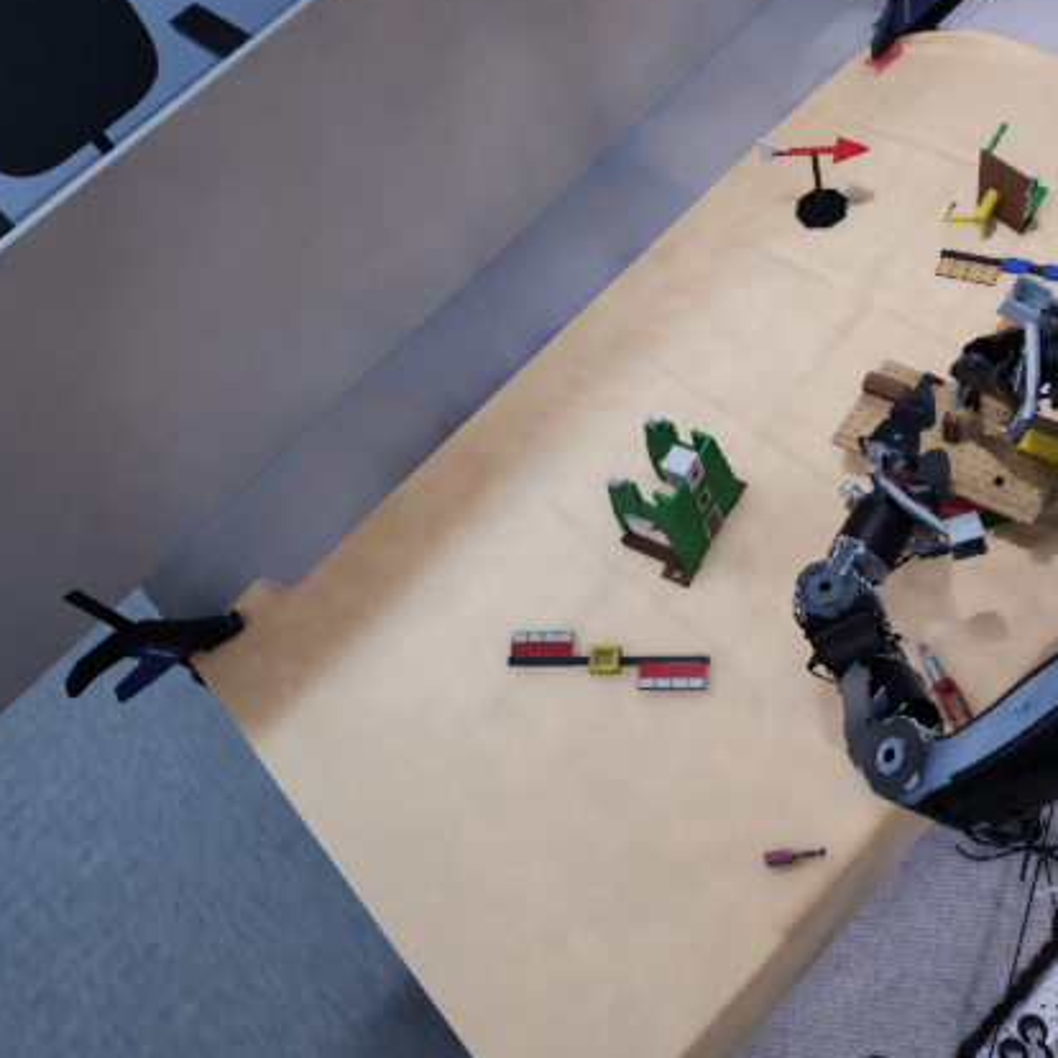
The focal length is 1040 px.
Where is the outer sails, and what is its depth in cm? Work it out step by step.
Location: (696, 668)
Endpoints: (511, 644), (705, 677)
Size in the image = sqrt((705 - 511)**2 + (677 - 644)**2) = 197 px
Real size ~ 21.7 cm
Distance from the camera = focal length * real size / size in the image = 1040 * 21.7 / 197 = 114.6 cm
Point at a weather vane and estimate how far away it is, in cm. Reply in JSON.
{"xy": [819, 208], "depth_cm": 134.5}
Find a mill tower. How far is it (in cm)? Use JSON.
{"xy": [691, 481], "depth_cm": 103.2}
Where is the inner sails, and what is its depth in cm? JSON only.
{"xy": [974, 269], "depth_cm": 123.0}
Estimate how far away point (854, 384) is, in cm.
119.4
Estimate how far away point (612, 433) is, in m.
1.25
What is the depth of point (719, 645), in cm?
107.1
